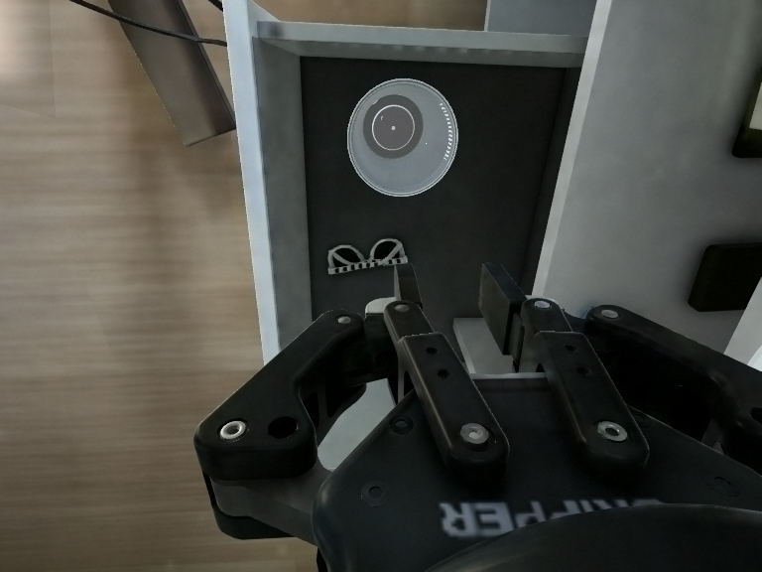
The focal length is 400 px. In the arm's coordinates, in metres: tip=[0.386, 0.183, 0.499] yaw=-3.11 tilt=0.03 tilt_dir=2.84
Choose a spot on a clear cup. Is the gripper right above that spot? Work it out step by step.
Clear cup: pixel (422, 138)
Going straight down, the gripper lands at: (388, 146)
Gap right in the picture ≈ 0.044 m
Gap up in the picture ≈ 0.011 m
Picture right, in the arm's axes = (cos(yaw), sin(yaw)) = (cos(-3.11), sin(-3.11)) = (-1.000, -0.032)
Picture up, in the arm's axes = (-sin(yaw), cos(yaw)) = (0.032, -1.000)
Move = gap right · picture right + gap up · picture up = 0.044 · (-1.000, -0.032) + 0.011 · (0.032, -1.000) = (-0.044, -0.012) m
New position = tip + move = (0.386, 0.183) + (-0.044, -0.012) = (0.342, 0.171) m
Length of the move = √((-0.044)² + (-0.012)²) = 0.046 m
Lined up (within 0.02 m)? 0.046 ≥ 0.02, so no
